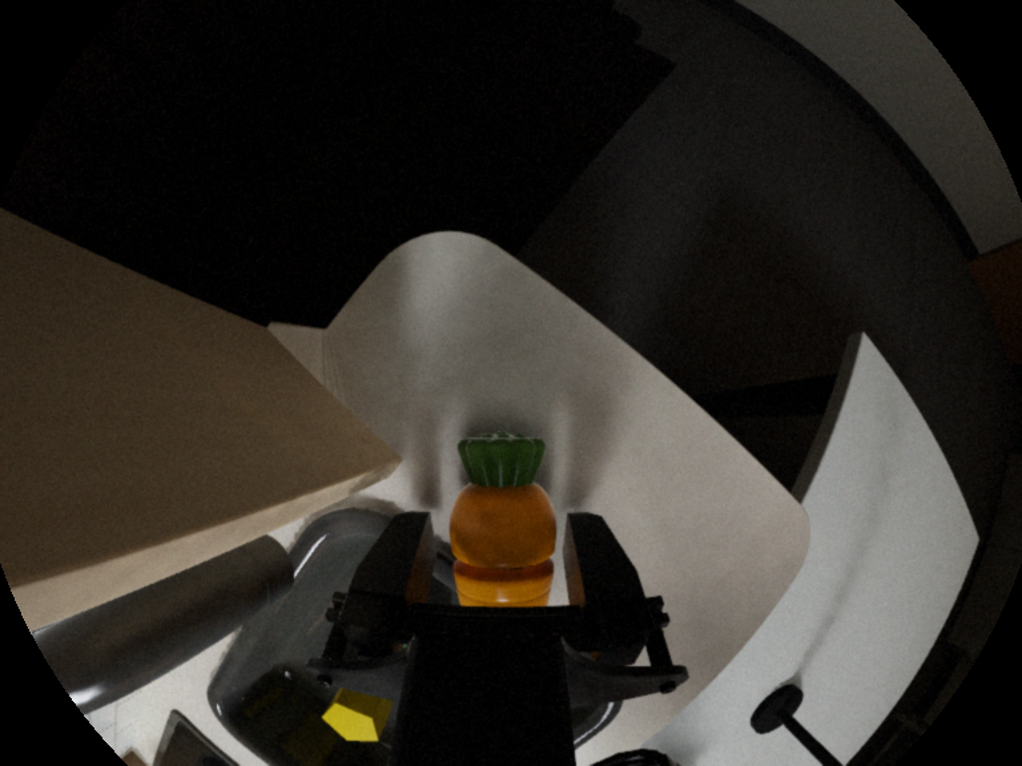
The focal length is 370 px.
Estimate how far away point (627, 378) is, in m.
0.15
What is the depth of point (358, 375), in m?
0.15
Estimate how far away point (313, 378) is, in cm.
14.7
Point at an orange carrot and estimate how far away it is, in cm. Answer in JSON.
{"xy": [490, 569], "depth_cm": 11.4}
